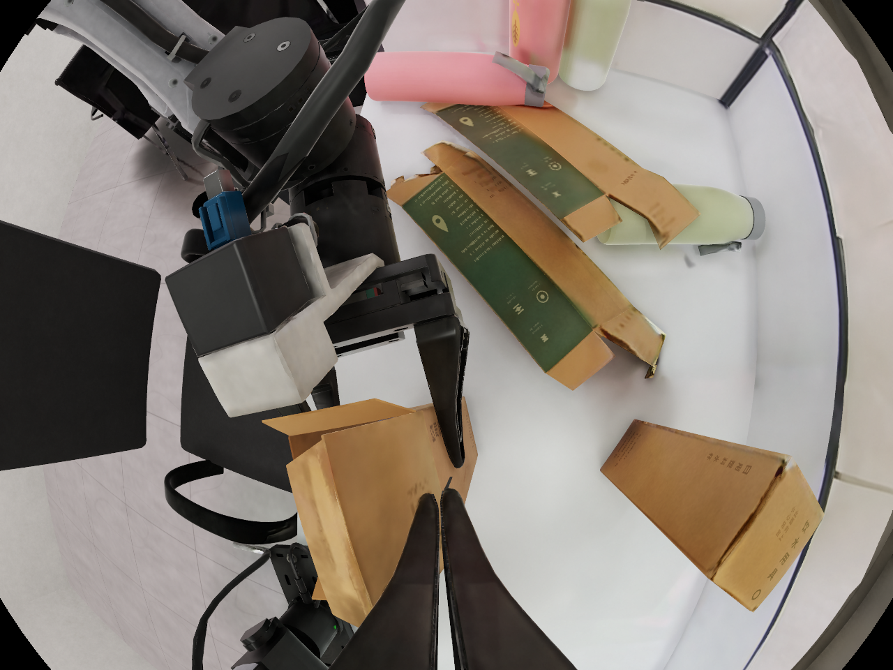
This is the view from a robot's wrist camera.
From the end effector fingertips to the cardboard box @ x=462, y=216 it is 27 cm.
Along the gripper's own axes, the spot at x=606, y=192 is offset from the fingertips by 15 cm to the right, 7 cm up and 23 cm forward.
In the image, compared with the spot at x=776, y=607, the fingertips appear higher.
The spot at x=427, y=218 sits 27 cm from the gripper's fingertips.
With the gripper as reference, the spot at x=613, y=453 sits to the right.
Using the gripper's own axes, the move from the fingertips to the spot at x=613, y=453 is 17 cm to the right, 16 cm down and 15 cm forward.
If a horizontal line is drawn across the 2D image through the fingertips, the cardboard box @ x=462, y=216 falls above it.
